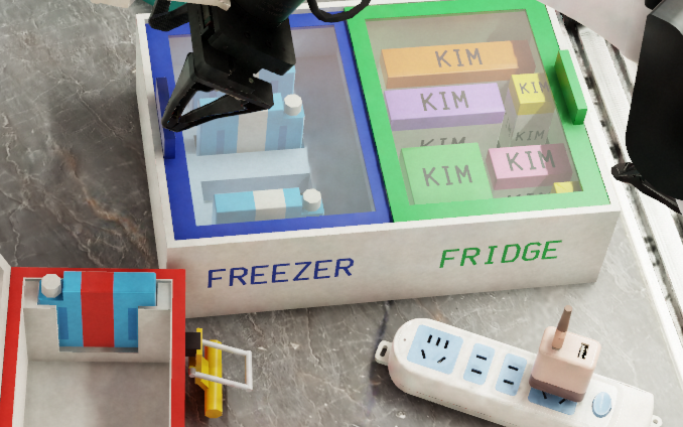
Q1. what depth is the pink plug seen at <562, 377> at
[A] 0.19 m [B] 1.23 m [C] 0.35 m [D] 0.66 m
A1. [B]

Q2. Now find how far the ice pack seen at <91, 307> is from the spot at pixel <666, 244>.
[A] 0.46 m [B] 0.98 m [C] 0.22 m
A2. [A]

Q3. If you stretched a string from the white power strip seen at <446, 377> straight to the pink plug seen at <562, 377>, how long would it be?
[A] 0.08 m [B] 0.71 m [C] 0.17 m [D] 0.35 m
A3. [A]

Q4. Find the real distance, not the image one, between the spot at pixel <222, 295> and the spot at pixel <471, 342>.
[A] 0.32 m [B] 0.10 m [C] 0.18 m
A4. [C]

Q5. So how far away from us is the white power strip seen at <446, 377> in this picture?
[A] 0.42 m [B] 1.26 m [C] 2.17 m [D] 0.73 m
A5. [B]

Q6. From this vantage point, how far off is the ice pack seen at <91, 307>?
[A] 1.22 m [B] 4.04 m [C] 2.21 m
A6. [A]

